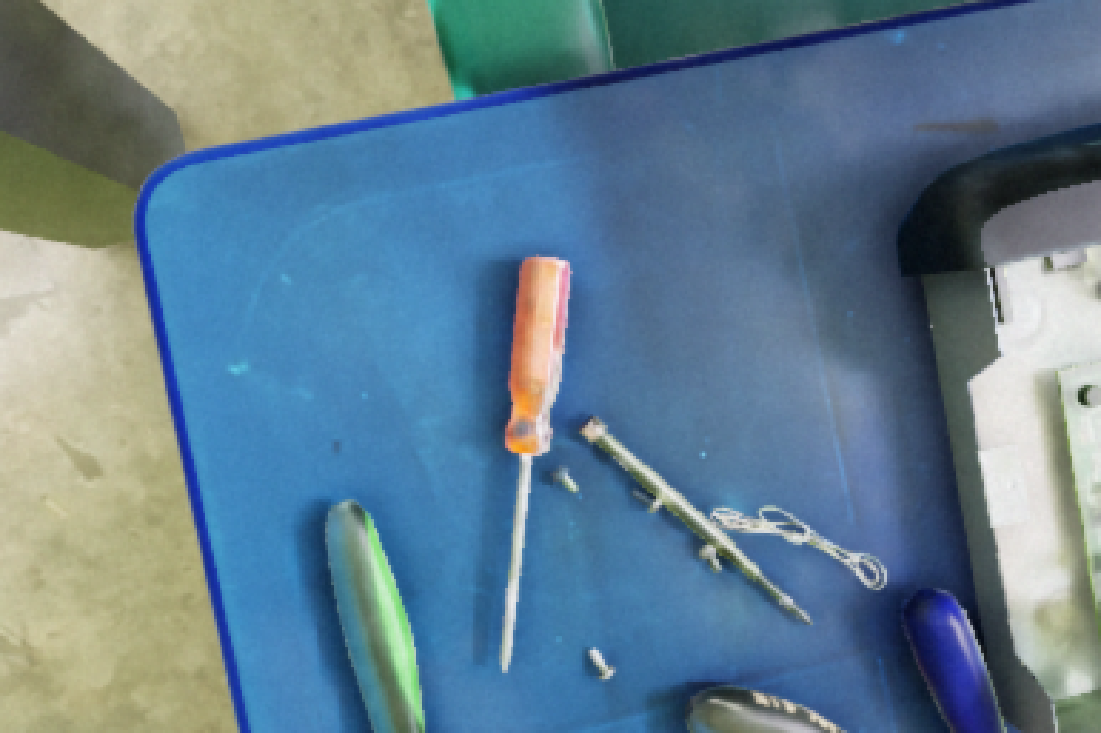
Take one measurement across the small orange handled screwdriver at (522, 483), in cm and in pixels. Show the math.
Actual span ≈ 12.6 cm
Opposite edges: (503, 672), (547, 256)
Span in pixels = sqrt((547 - 503)^2 + (672 - 256)^2) = 418 px
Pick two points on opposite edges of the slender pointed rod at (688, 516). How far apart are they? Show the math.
Actual span ≈ 9.7 cm
Opposite edges: (584, 422), (807, 624)
Span in pixels = sqrt((807 - 584)^2 + (624 - 422)^2) = 301 px
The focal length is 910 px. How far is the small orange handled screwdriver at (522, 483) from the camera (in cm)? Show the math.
Distance = focal length * actual span / span in pixels = 910 * 12.6 / 418 = 27.4 cm
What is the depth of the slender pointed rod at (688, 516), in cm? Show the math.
Distance = focal length * actual span / span in pixels = 910 * 9.7 / 301 = 29.3 cm
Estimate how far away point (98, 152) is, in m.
0.632
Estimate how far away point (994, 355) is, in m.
0.259
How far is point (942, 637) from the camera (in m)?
0.278
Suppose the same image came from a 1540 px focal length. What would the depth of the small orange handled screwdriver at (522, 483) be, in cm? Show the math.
Distance = focal length * actual span / span in pixels = 1540 * 12.6 / 418 = 46.4 cm
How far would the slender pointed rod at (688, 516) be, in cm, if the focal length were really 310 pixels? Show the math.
Distance = focal length * actual span / span in pixels = 310 * 9.7 / 301 = 10.0 cm
